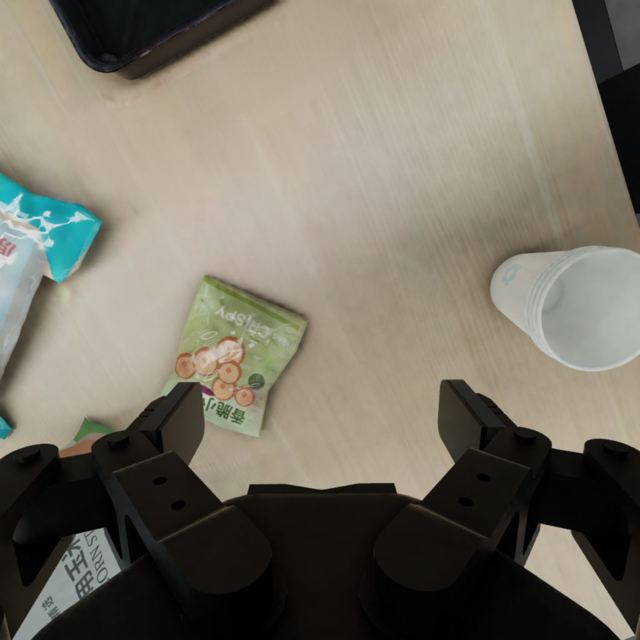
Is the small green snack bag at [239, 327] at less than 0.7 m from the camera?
yes
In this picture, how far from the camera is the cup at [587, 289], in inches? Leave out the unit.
11.5
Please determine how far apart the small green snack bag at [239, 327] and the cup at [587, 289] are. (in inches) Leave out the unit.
10.2
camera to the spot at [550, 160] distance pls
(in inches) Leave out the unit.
12.3
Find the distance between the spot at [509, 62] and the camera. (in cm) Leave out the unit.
29.8
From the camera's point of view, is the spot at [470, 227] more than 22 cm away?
yes
